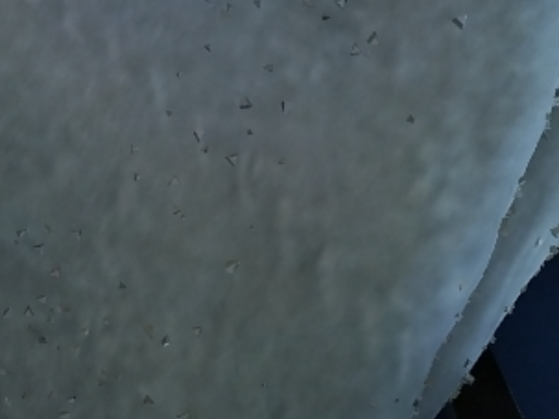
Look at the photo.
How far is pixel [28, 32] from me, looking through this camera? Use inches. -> The depth is 4.8 in.
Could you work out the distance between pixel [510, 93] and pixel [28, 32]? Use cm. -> 4.4 cm
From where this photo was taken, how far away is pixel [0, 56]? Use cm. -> 12.2 cm.
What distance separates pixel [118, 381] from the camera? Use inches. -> It's roughly 5.0 in from the lens.
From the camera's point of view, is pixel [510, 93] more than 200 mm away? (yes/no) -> No
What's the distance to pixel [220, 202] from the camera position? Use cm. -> 12.1 cm, roughly.
